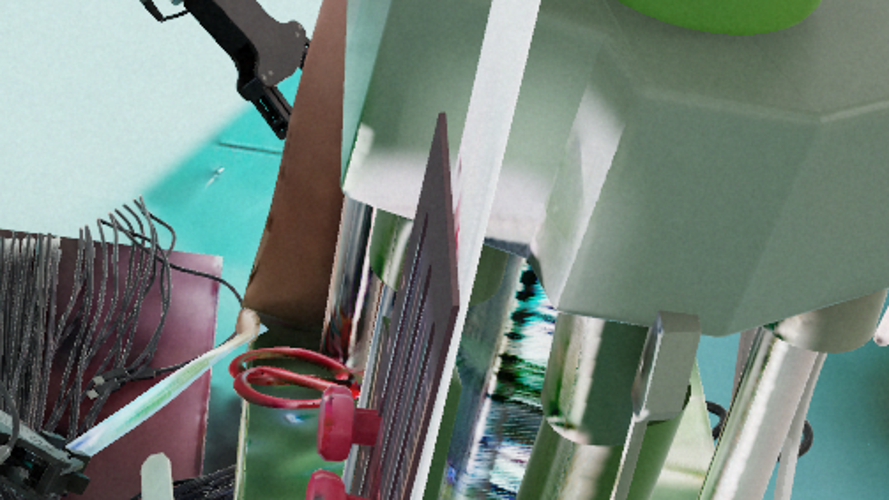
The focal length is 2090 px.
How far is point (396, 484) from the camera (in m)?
0.76
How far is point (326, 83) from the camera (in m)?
1.22
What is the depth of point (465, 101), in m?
0.83
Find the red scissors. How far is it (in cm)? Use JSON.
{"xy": [338, 371], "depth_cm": 128.2}
